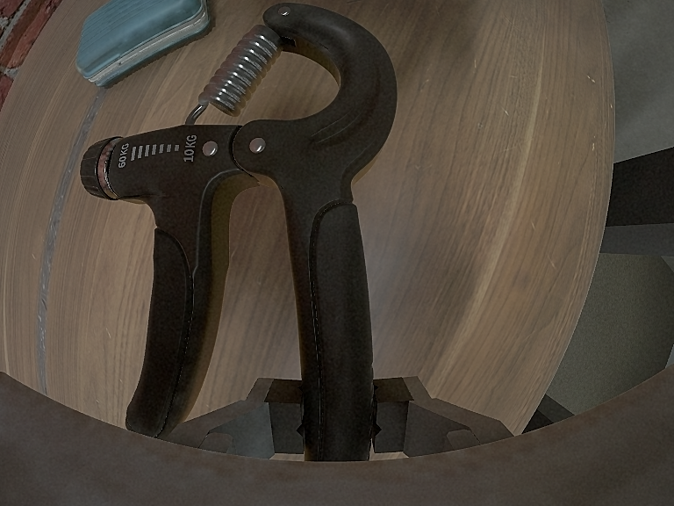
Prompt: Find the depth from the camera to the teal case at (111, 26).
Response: Estimated at 12.7 centimeters.

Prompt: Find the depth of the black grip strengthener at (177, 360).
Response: Estimated at 6.5 centimeters.

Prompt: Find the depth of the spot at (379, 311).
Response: Estimated at 18.3 centimeters.

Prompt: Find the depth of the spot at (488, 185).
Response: Estimated at 18.1 centimeters.

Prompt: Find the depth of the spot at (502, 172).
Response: Estimated at 18.1 centimeters.

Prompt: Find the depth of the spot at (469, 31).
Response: Estimated at 17.7 centimeters.

